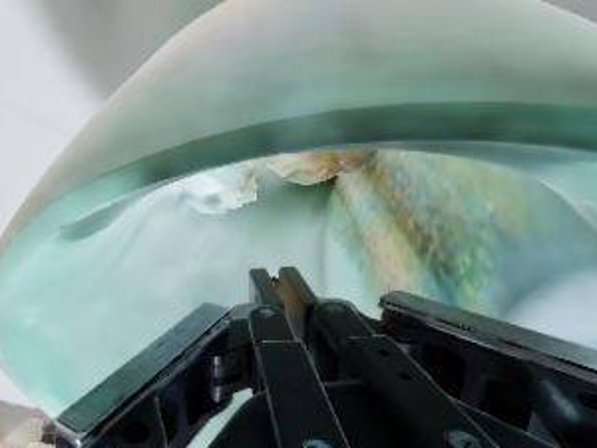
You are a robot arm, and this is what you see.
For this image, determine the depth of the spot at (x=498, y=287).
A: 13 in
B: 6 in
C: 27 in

B

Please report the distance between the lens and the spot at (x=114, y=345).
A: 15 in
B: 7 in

B

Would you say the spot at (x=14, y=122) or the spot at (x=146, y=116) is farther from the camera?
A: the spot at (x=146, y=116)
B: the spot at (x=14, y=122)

B

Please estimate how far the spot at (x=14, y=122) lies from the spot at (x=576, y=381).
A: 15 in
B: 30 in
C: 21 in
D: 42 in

A

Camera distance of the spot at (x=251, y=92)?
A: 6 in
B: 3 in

B

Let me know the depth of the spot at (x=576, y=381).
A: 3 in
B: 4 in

B

